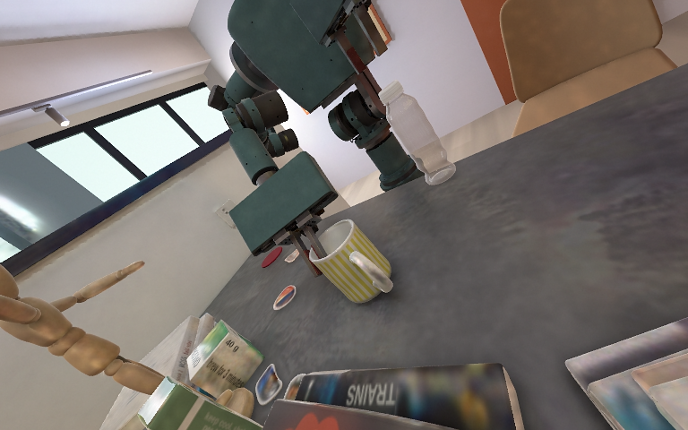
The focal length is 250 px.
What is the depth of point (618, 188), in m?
0.245
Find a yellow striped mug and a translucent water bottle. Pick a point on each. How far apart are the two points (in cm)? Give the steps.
Yellow striped mug: pixel (368, 270), depth ≈ 28.0 cm
Translucent water bottle: pixel (420, 143), depth ≈ 43.1 cm
Gap across the image ≈ 21.4 cm
Depth gap = 43.1 − 28.0 = 15.1 cm
Straight-line distance = √(gap across the image² + depth gap²) = √(21.4² + 15.1²) = 26.2 cm
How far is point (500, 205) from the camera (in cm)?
32.9
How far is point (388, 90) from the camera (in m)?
0.406
